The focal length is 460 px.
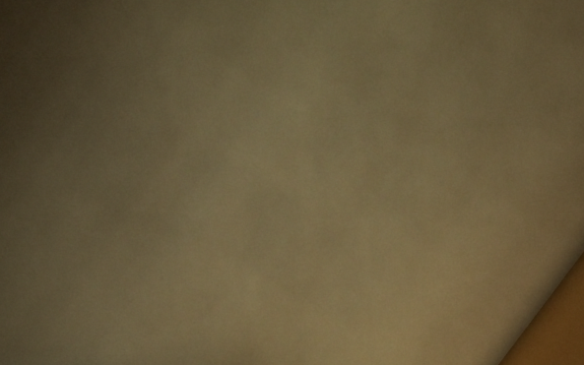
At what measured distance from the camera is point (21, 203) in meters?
0.227

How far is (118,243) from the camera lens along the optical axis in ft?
0.747

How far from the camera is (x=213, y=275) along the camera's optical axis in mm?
227

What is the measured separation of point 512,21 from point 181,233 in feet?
0.621

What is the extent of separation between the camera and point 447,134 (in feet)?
0.721

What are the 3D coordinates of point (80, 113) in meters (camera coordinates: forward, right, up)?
(0.224, -0.100, 0.033)

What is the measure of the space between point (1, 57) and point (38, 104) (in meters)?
0.027

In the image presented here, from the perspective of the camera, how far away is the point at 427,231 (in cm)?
22.3

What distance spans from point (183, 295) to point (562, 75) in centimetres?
21.4

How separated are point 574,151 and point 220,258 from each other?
7.17 inches

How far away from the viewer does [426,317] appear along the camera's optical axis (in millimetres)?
226

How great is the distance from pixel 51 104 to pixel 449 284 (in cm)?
21.2

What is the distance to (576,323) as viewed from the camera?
19.7cm

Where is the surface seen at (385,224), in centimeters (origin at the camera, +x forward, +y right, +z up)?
(22.3, 4.6, -2.1)

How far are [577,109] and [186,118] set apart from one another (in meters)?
0.189

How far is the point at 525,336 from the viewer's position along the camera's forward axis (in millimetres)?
221

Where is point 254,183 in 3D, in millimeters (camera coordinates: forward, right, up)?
(224, -18, -1)

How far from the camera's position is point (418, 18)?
0.217 m
